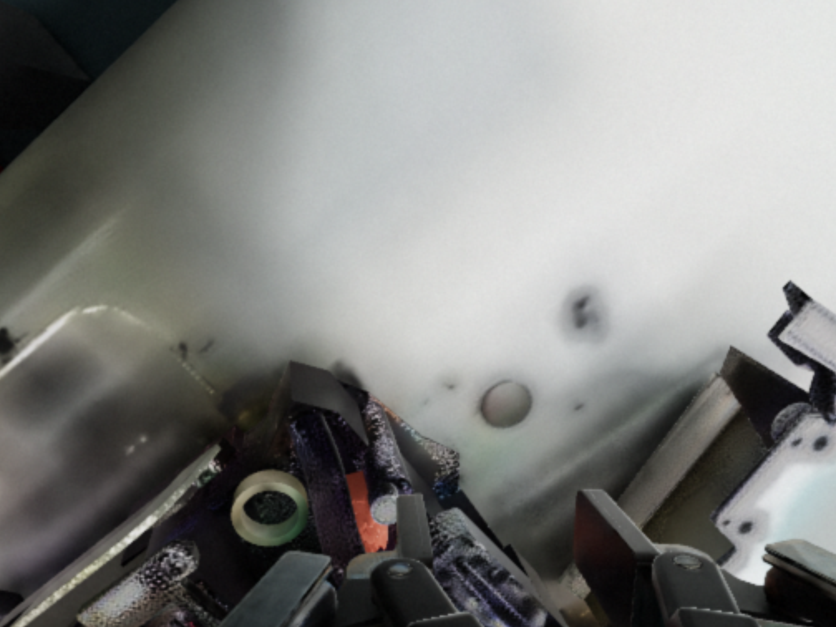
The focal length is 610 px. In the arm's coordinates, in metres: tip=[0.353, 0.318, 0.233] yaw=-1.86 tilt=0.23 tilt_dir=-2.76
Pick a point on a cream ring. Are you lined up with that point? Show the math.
Cream ring: pixel (281, 534)
Going straight down, the gripper lands at: (397, 340)
Gap right in the image ≈ -0.064 m
Gap up in the image ≈ -0.066 m
Image right, in the arm's axes = (cos(yaw), sin(yaw)) = (cos(-1.86), sin(-1.86)) = (-0.285, -0.958)
Image up, in the arm's axes = (-sin(yaw), cos(yaw)) = (0.958, -0.285)
Move = gap right * image right + gap up * image up = -0.064 * (-0.285, -0.958) + (-0.066) * (0.958, -0.285) = (-0.045, 0.080) m
Target = tip + move = (0.353, 0.318) + (-0.045, 0.080) = (0.308, 0.398) m
Length of the move = sqrt((-0.045)^2 + 0.080^2) = 0.092 m
Lined up (within 0.02 m)? 0.092 >= 0.02, so no
